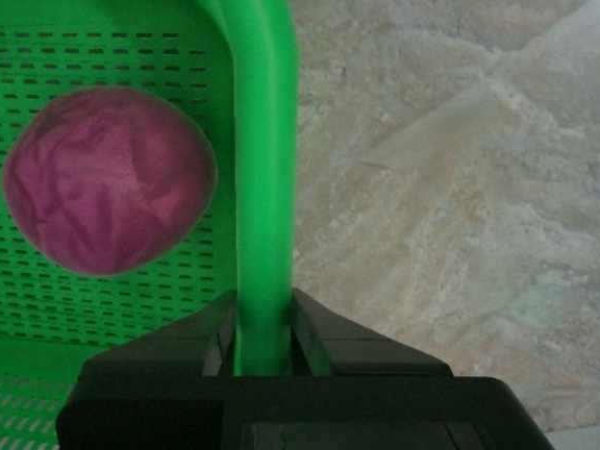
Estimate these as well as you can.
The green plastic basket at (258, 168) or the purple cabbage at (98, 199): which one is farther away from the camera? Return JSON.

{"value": "purple cabbage"}

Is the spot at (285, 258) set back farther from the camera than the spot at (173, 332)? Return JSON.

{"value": true}

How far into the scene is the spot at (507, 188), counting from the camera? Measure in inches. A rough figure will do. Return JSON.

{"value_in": 8}

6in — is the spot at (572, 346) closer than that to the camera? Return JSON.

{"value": false}

